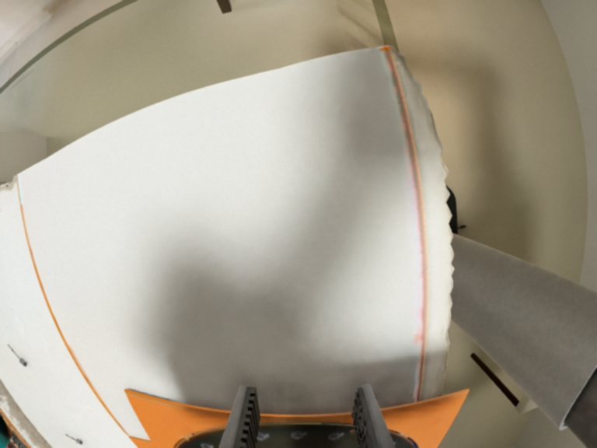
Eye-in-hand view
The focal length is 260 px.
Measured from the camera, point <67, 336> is 10 centimetres away.
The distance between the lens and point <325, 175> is 9 centimetres.
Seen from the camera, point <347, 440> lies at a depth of 11 centimetres.
